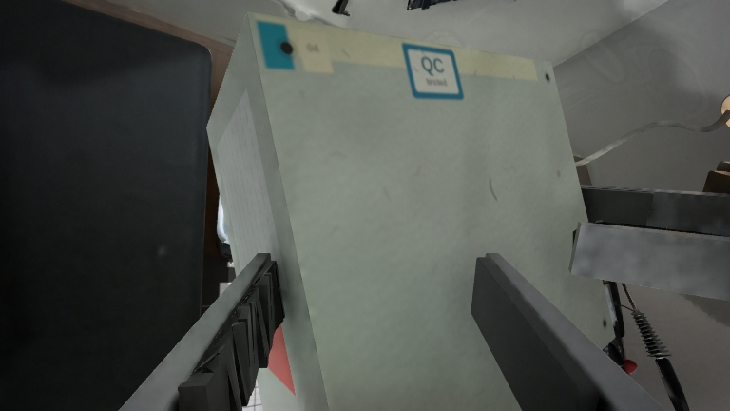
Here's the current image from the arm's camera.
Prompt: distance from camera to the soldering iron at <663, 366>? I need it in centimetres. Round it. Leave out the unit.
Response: 55

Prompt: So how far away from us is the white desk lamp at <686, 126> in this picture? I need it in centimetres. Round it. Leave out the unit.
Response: 44

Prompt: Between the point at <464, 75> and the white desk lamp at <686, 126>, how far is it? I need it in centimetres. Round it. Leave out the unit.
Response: 51

